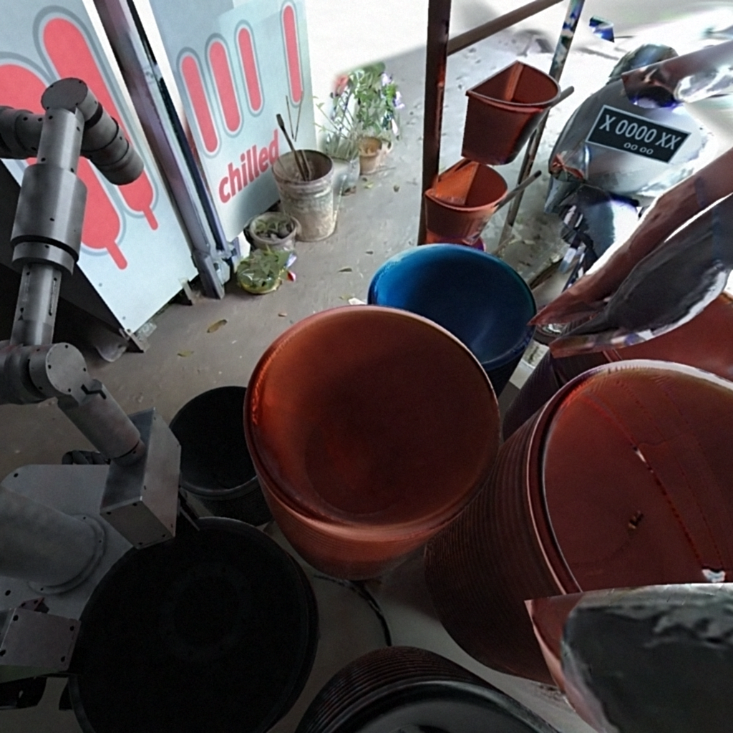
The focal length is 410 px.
Prompt: Which one is closer to the lens, pixel 132,711 or pixel 149,252, in this image?
Response: pixel 132,711

Prompt: how far is the pot rack at pixel 441,9 from the green plant at pixel 262,274 in real life
Measure in cm. Number only.
Response: 150.6

Prompt: How far off is the orange container at pixel 324,431 from whoever took this picture, in cm? Number only.
Response: 65.6

Prompt: How far does the green plant at pixel 262,274 lie from the point of view of this shot, in cm? Number only.
Response: 198.7

Prompt: Which is closer: the pot rack at pixel 441,9, the weathered planter at pixel 308,189?
Response: pot rack

Prompt: How far is the orange container at pixel 324,431 away from pixel 149,252, in cm? Number only.
Response: 139.8

Prompt: Which is farther away in this picture, pixel 100,442 or pixel 212,469?
Response: pixel 212,469

Prompt: Does pixel 122,620 appear closer to the camera than pixel 19,317 in this picture? (yes/no)
Response: no

